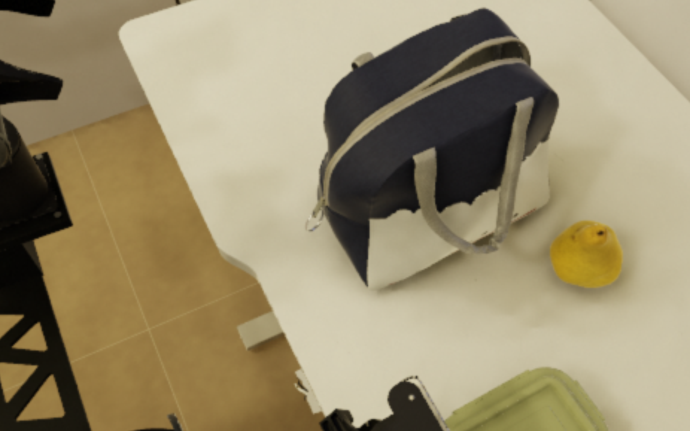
Query: I want the one farther from the camera, the lunch bag at <421, 182> or the yellow pear at <570, 254>.
Result: It would be the yellow pear.
Query: I want the one farther from the camera, the spot at pixel <541, 212> or the spot at pixel <306, 403>.
Result: It would be the spot at pixel <306, 403>.
Query: I want the one farther from the camera, the spot at pixel <206, 134> or the spot at pixel <617, 397>.
Result: It would be the spot at pixel <206, 134>.
Query: I want the one farther from the camera, the spot at pixel <255, 170> or the spot at pixel <130, 178>.
Result: It would be the spot at pixel <130, 178>.
Query: Less than 40 centimetres between the lens and the spot at pixel <324, 363>? Yes or no?
Result: No
Query: What's the length of the vector from the lunch bag at <421, 182> to the spot at pixel <324, 363>?
Result: roughly 22.2 centimetres
